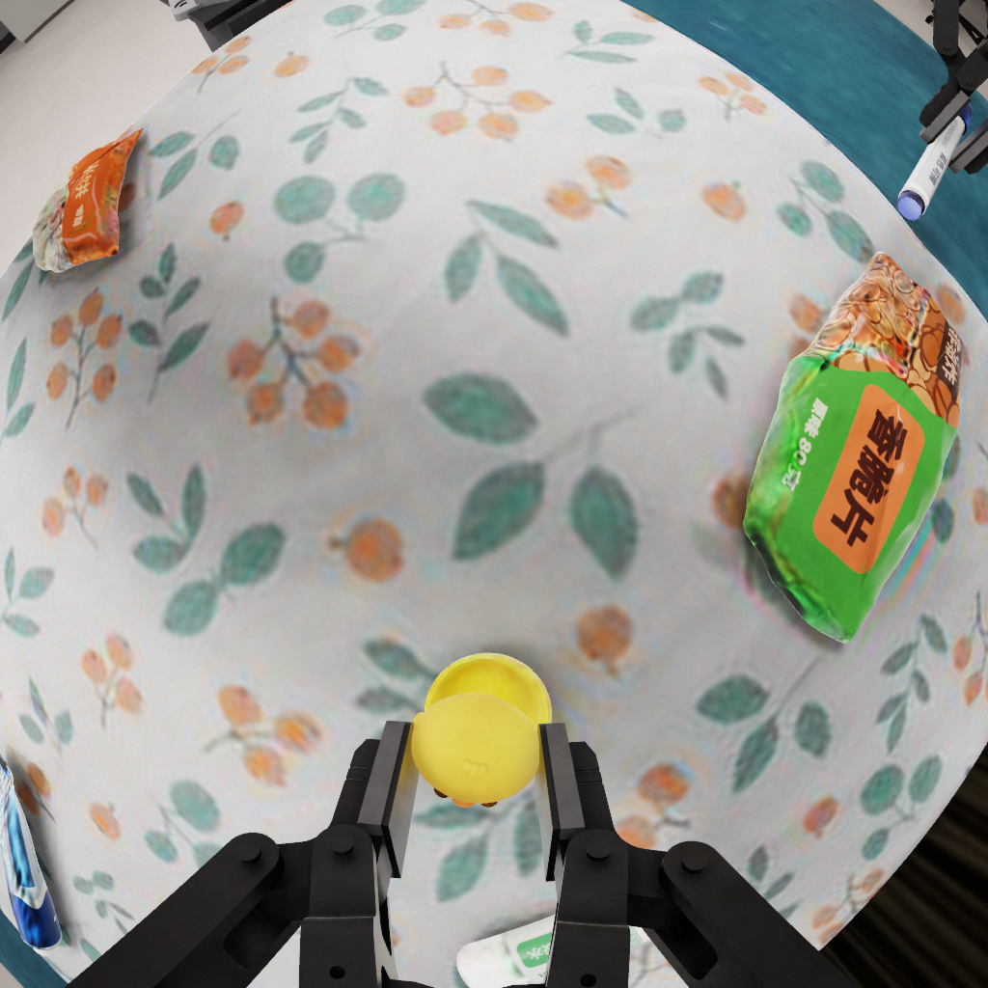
From the hand's current position, the white marker pen at (920, 188) is to the right.
The z-distance from the camera to the white marker pen at (920, 188) is 13.0 cm.
